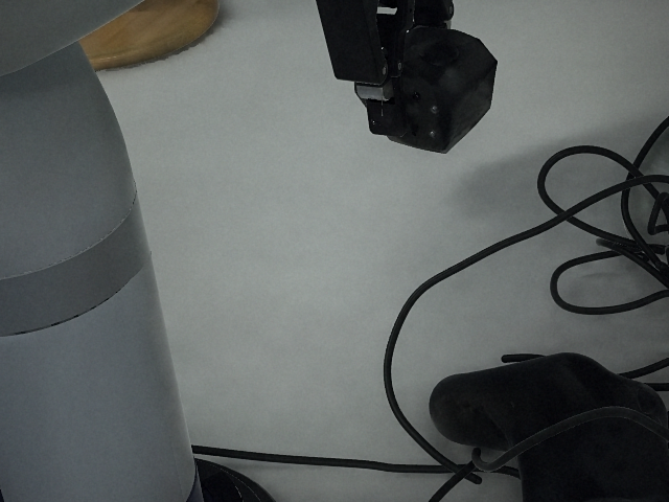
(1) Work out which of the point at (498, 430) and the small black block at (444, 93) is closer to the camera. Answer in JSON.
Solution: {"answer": "point at (498, 430)"}
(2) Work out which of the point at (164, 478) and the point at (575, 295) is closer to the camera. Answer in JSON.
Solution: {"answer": "point at (164, 478)"}
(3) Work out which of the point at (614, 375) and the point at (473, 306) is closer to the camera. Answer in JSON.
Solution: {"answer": "point at (614, 375)"}
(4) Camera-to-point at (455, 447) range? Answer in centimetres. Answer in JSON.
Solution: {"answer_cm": 70.5}
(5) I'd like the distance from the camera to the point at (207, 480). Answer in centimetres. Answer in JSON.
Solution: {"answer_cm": 65.0}
